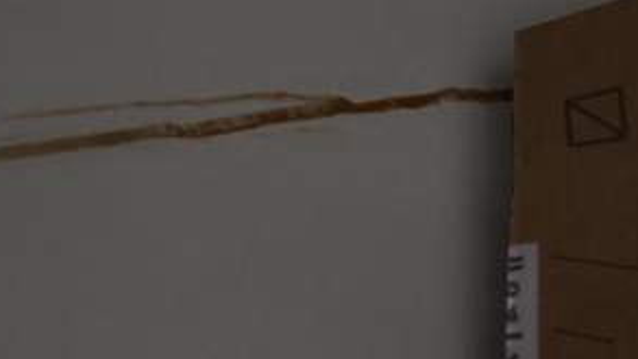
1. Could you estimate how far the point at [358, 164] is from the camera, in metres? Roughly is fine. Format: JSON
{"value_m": 0.23}
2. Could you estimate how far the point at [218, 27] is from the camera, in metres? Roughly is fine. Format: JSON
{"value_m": 0.25}
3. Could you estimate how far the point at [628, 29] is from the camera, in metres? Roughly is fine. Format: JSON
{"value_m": 0.22}
